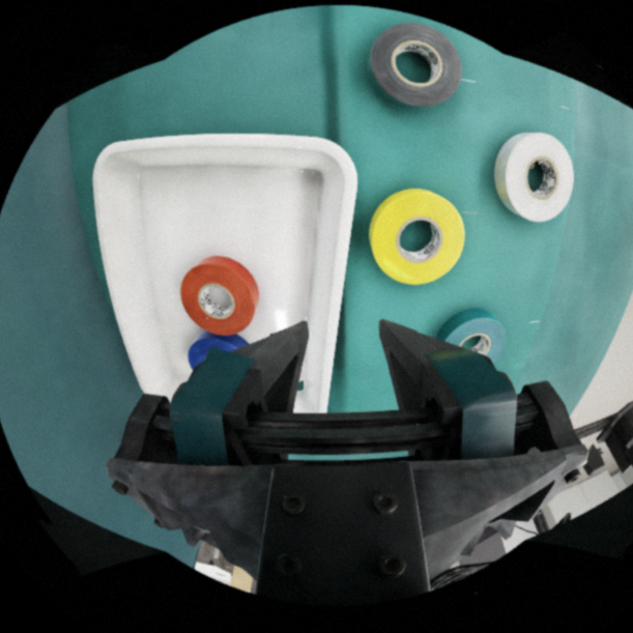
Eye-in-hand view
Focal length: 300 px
### I'd like the distance from the camera to the white tape roll at 529,204. Measure in inches.
~7.1 in.

### How much distance separates the camera from the dark tape roll at 428,41 (inches)?
~5.0 in.

### what is distance of the orange red tape roll at 190,289 to the camera
Measure in inches.
~10.1 in.

### Of point 250,4 and point 504,305, which one is farther from the camera?
Point 504,305.

### I'm wondering how far the yellow tape roll at 443,214 is from the orange red tape roll at 190,289. Measure in inches.
~8.9 in.

### Estimate the distance that separates point 504,305 and the white tape roll at 529,204. Measure in inches.
~4.3 in.

### How far does the yellow tape roll at 443,214 lie from the point of view of this shot (inches)?
~7.7 in.

